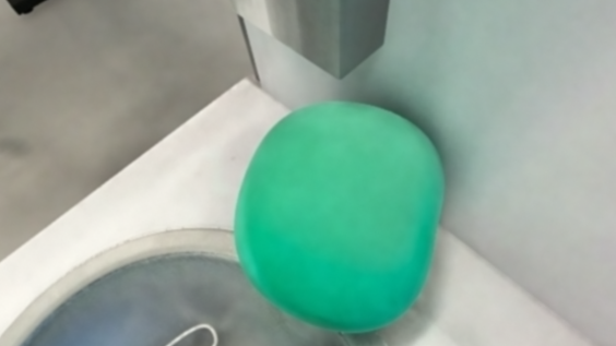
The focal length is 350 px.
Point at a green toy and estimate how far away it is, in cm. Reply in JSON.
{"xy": [304, 219], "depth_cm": 8.0}
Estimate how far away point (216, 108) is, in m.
0.17
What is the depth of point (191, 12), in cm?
93.7
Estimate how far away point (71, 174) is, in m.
0.74
